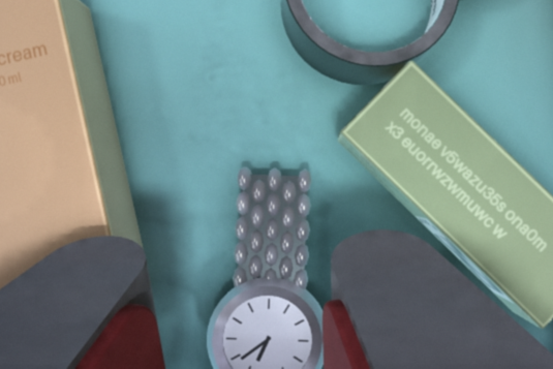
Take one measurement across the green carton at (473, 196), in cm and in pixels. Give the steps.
True size ≈ 2.4 cm
Endpoints: (435, 236), (512, 156)
Apparent size = √((512 − 435)² + (236 − 156)²) = 111 px
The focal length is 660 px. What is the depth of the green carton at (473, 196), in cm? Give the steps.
Distance from the camera = focal length × true size / apparent size = 660 × 2.4 / 111 = 14.3 cm
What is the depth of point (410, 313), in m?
0.104
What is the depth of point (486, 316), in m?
0.102
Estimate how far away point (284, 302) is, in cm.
14.6
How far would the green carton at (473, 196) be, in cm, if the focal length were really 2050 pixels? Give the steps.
Distance from the camera = focal length × true size / apparent size = 2050 × 2.4 / 111 = 44.3 cm
